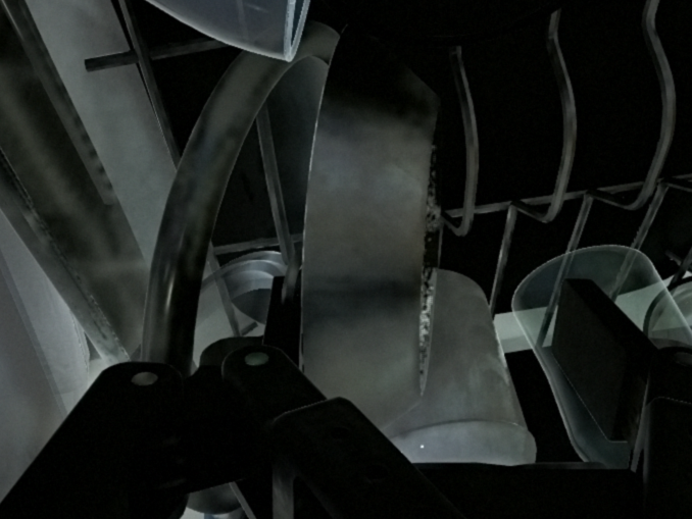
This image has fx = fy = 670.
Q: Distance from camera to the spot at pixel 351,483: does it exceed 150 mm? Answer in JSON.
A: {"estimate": false}
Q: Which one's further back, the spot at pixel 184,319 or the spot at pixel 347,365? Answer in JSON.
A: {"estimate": "spot at pixel 347,365"}
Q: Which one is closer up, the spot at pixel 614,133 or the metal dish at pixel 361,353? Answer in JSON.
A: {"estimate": "metal dish at pixel 361,353"}
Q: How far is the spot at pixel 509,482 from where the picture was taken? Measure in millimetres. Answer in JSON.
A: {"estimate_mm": 93}
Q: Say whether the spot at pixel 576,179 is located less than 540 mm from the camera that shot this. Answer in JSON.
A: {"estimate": true}
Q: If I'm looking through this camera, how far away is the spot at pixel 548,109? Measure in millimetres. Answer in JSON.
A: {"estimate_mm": 299}
